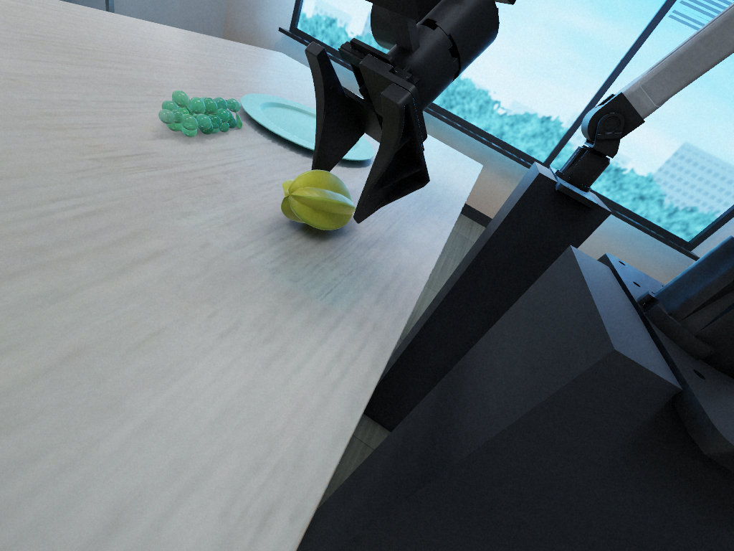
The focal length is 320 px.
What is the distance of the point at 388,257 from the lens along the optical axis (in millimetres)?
361

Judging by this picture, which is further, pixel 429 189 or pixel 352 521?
pixel 429 189

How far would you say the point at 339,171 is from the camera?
1.637ft

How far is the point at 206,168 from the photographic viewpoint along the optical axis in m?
0.350

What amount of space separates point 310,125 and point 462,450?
1.873 ft

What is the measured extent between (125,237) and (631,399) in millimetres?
331

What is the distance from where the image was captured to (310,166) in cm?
47.0

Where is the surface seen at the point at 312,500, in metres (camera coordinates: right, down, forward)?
(-0.027, 0.111, 0.156)

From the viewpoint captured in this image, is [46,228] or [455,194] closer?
[46,228]

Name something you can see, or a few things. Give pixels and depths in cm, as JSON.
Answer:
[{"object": "turquoise plate", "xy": [302, 121], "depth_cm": 59.3}, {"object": "yellow starfruit", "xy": [332, 198], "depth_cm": 30.0}]

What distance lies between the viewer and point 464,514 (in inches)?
9.96

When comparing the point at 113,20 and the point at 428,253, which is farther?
the point at 113,20

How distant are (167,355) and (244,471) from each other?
0.078 m

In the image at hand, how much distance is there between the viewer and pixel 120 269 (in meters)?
0.211

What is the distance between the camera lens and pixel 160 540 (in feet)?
0.413

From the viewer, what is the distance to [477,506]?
0.243 meters

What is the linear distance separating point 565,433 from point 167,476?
0.684 feet

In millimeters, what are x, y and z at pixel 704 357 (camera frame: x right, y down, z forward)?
(184, 45, 173)
